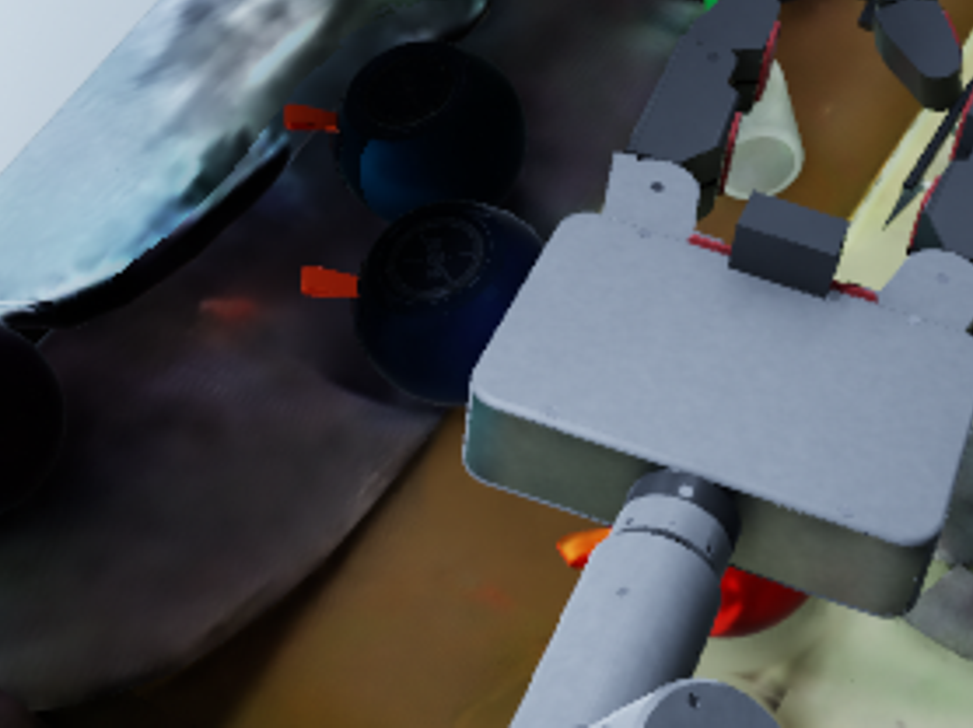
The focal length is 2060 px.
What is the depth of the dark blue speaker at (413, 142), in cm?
137.7
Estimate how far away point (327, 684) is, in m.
1.222
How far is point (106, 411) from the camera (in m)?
1.386
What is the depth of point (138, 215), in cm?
139.5
